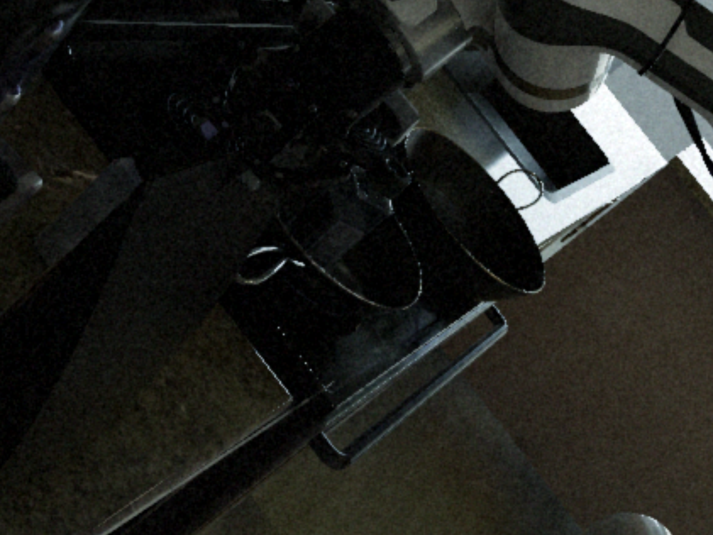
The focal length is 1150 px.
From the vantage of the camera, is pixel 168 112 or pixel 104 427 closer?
pixel 104 427

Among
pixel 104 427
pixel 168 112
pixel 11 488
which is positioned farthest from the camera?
pixel 168 112

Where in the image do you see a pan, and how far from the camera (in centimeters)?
(444, 210), 193.6 centimeters

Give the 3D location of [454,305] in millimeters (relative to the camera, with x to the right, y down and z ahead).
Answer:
(154, 59, 1788)

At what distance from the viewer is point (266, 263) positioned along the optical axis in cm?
141.9

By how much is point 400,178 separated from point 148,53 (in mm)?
411

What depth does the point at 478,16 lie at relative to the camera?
0.871 metres

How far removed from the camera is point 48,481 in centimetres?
101.1

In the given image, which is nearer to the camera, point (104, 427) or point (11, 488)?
point (11, 488)

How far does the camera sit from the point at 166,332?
0.972m

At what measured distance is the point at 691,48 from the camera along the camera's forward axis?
76.0 cm

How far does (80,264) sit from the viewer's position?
774 mm

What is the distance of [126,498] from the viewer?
106.3 centimetres

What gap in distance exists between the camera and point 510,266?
1.908 m

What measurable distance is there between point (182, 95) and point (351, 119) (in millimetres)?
739

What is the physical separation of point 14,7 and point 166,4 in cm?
74.1

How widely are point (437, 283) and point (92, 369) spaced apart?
0.986 meters

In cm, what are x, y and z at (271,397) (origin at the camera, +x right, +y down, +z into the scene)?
(-9.3, 14.5, 132.0)
